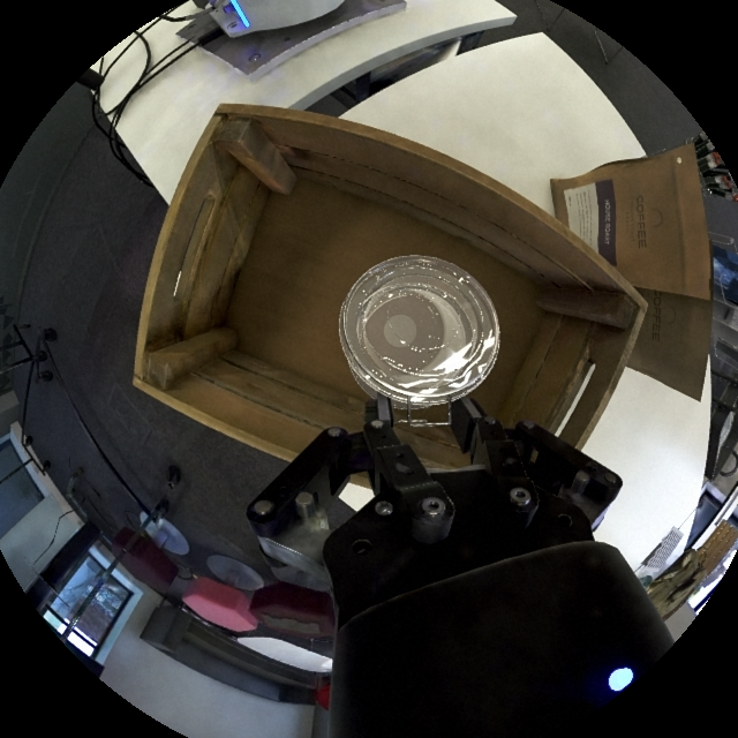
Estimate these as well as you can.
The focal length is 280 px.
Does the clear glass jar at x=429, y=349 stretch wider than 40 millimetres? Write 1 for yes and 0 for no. 1
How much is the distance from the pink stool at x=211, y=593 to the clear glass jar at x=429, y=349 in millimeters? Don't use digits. one thousand nine hundred nine millimetres
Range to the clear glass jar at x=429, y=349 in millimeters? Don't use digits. one hundred forty-six millimetres
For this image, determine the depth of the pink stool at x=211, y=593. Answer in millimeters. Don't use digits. one thousand one hundred fifteen millimetres
